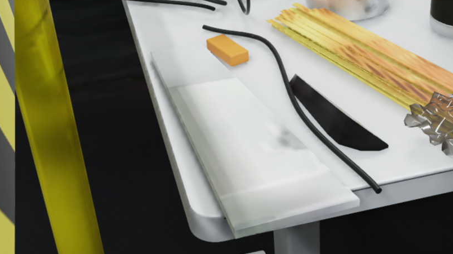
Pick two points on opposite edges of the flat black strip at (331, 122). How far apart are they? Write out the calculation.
Physical size: about 2.4 cm
Opposite edges: (325, 131), (342, 109)
Size in pixels = sqrt((342 - 325)^2 + (131 - 109)^2) = 28 px
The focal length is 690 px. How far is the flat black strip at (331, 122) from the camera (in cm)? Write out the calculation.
Distance from the camera = focal length * physical size / size in pixels = 690 * 2.4 / 28 = 59.1 cm
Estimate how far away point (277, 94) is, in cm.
65.3
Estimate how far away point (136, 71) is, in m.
2.391
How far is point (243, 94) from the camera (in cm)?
64.1
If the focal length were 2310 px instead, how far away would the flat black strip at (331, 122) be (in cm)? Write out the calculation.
Distance from the camera = focal length * physical size / size in pixels = 2310 * 2.4 / 28 = 198.0 cm
